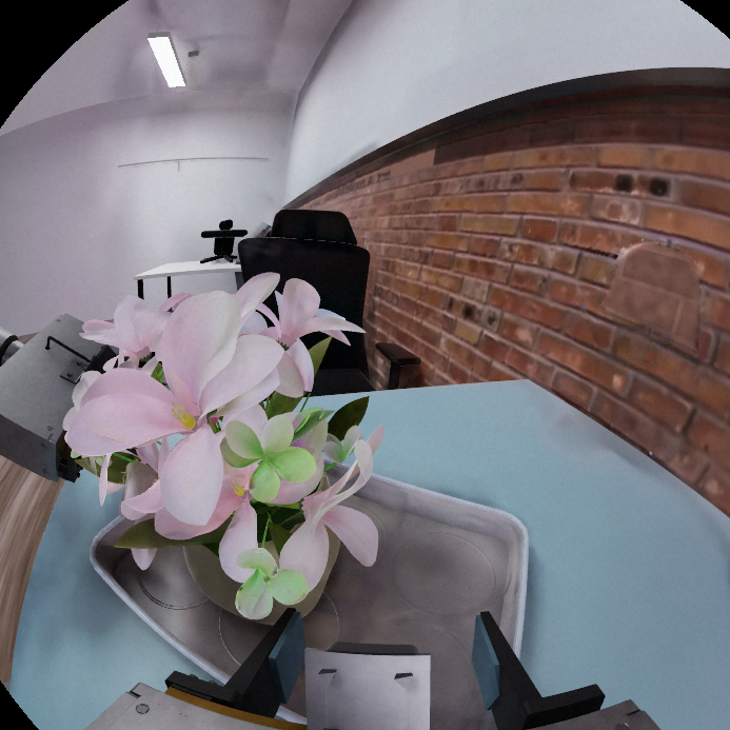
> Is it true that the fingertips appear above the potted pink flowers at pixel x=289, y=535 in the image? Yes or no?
No.
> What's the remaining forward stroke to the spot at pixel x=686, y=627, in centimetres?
Close to 5.3cm.
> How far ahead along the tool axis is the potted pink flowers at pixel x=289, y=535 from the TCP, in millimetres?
7mm more.
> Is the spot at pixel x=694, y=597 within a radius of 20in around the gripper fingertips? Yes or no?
yes
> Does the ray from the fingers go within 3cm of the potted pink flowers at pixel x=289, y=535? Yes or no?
no
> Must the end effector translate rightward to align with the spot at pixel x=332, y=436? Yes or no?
no
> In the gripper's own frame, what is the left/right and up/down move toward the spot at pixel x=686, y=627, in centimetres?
Move 26.5cm right and 8.9cm down.
